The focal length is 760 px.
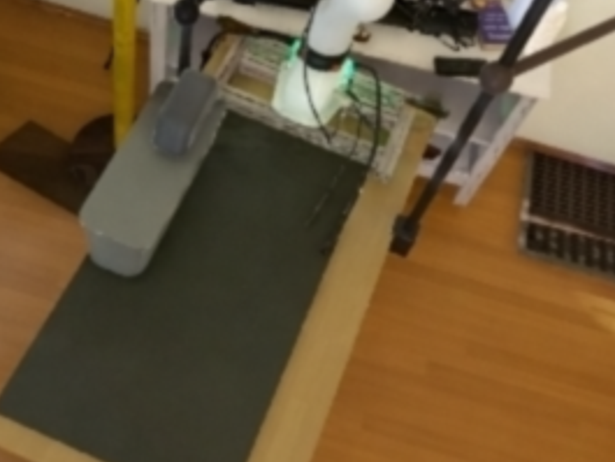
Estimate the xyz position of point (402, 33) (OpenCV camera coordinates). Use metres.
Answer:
(0.276, -0.582, 2.281)

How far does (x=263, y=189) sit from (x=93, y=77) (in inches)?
52.13

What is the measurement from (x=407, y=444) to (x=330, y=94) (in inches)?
43.60

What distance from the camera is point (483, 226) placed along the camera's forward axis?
278.0cm

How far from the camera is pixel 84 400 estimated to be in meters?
1.427

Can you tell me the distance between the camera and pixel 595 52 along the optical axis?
8.544 feet

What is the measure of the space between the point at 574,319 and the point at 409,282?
576 millimetres

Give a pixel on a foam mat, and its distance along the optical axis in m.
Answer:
[196,349], 1.526 m

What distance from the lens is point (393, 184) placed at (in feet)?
6.073

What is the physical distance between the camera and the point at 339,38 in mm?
1736

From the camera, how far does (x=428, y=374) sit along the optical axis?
8.009 ft

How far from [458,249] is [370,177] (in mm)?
957

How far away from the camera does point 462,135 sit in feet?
4.860

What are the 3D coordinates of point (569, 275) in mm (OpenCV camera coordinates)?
(912, 155, 2743)

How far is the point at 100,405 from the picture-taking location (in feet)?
4.687
